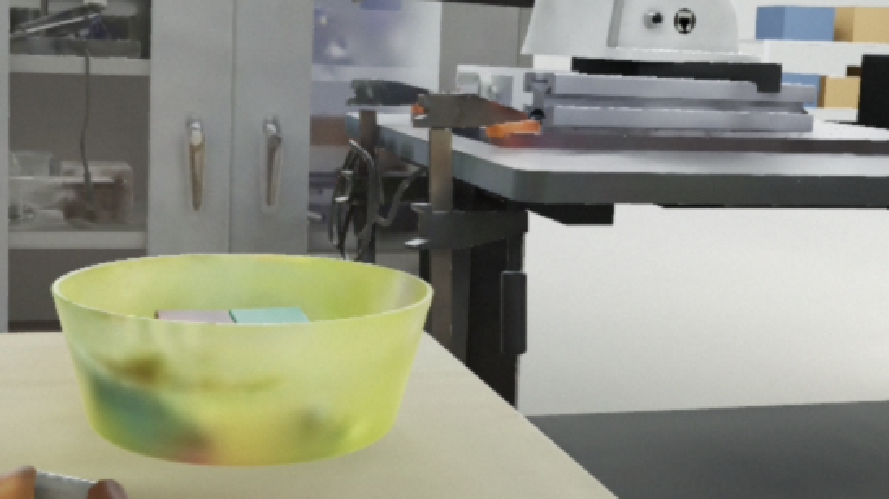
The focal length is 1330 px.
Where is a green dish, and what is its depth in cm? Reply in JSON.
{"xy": [342, 400], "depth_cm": 39.2}
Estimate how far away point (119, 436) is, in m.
0.40
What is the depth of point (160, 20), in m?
1.86
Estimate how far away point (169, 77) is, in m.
1.88
